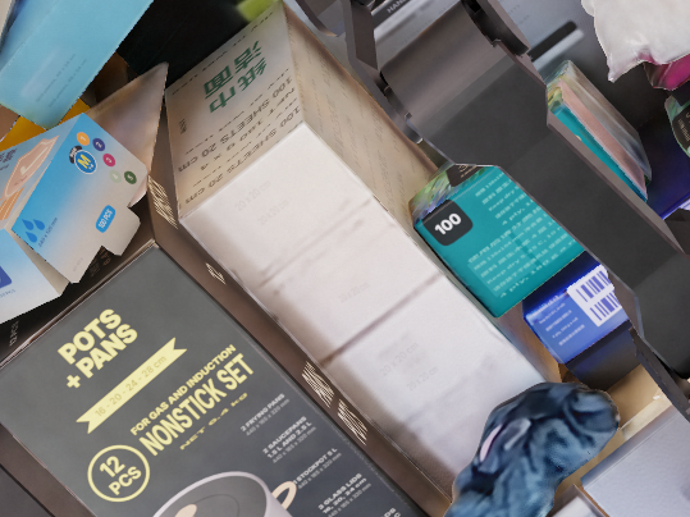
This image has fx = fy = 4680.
3D distance between the surface at column 446, row 95 and the surface at column 657, row 325: 0.8 ft
estimated depth of the white bag at column 645, row 21: 10.6 ft
the surface at column 657, row 325 observed depth: 9.0 ft
